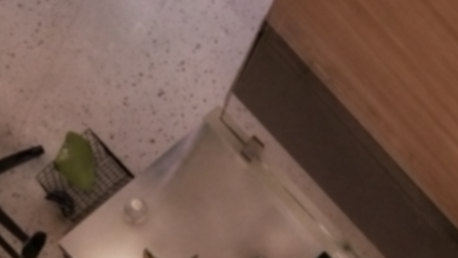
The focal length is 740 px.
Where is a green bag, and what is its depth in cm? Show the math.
Pixel: (75, 172)
Endpoints: (69, 181), (87, 141)
Apparent size = √((87 - 69)² + (181 - 141)²) = 44 px
Physical size ≈ 18.3 cm
Depth = focal length × physical size / apparent size = 740 × 18.3 / 44 = 307.8 cm
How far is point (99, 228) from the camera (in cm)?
232.4
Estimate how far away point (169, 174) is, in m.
2.411
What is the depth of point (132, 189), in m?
2.372
